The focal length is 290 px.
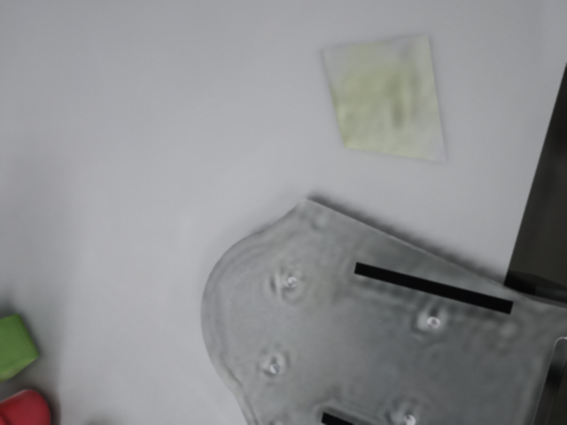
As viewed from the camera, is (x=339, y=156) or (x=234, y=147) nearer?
(x=339, y=156)

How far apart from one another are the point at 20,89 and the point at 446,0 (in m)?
0.420

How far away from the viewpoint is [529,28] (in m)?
0.187

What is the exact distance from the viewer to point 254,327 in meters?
0.227

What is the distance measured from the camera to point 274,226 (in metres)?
0.220

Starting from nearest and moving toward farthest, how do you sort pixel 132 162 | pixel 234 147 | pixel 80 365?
1. pixel 234 147
2. pixel 132 162
3. pixel 80 365

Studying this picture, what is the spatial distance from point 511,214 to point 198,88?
0.260 metres

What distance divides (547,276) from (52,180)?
97.7cm

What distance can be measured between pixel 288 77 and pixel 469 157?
14.6 centimetres

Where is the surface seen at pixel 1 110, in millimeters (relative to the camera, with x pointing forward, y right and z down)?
(329, -320, -116)

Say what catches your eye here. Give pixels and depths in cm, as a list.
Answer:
- pale yellow sticky note (378,120): 21.2 cm

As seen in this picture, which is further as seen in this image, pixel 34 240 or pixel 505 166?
pixel 34 240

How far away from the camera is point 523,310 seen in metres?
0.176

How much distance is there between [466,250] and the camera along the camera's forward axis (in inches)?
7.89

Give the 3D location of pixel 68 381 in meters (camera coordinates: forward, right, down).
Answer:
(0.309, -0.229, 0.180)

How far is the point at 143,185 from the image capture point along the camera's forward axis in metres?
0.276

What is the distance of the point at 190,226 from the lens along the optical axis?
262mm

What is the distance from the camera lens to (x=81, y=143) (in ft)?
0.972
